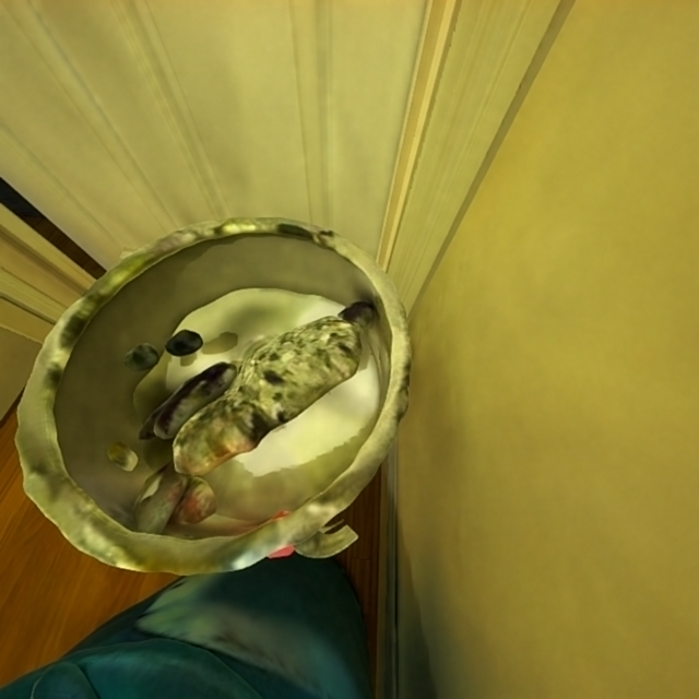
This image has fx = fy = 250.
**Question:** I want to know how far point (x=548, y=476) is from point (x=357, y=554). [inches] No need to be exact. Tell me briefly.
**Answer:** Just about 24 inches.

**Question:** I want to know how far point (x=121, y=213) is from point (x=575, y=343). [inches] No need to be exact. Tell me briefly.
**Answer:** Just about 31 inches.

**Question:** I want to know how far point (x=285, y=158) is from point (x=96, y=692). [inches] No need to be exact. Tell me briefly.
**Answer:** Just about 22 inches.

